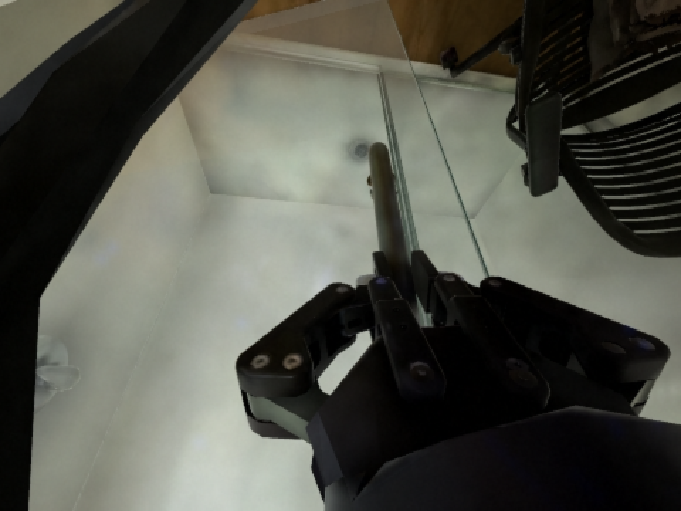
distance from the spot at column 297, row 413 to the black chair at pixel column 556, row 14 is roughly 82.5 centimetres
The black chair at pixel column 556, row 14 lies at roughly 53.3 centimetres from the camera.
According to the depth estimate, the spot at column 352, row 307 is 11.9 centimetres from the camera.
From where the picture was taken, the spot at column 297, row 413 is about 7.6 centimetres away.
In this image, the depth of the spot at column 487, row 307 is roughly 9.4 centimetres.
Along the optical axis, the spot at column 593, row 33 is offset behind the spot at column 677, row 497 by 51.0 centimetres.
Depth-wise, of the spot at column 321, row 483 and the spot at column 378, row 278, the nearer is the spot at column 321, row 483.
